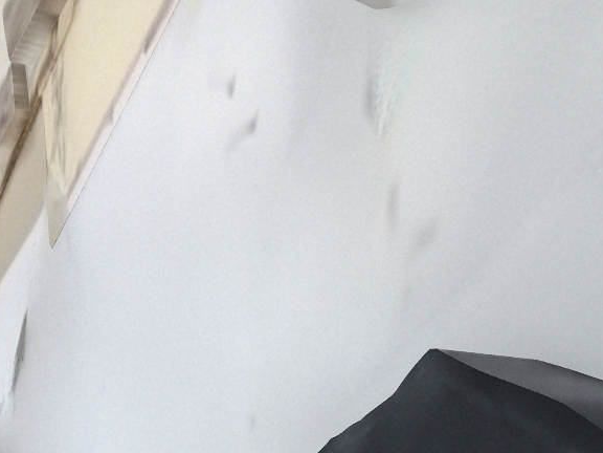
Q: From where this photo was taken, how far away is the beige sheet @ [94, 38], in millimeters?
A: 839 millimeters.
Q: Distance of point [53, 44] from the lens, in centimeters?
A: 94.3 centimeters.
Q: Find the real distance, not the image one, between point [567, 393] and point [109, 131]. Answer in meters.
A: 0.582 meters.
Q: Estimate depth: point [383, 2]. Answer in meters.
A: 0.434 meters.
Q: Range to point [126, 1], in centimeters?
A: 77.7 centimeters.
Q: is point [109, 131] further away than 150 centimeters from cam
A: No.
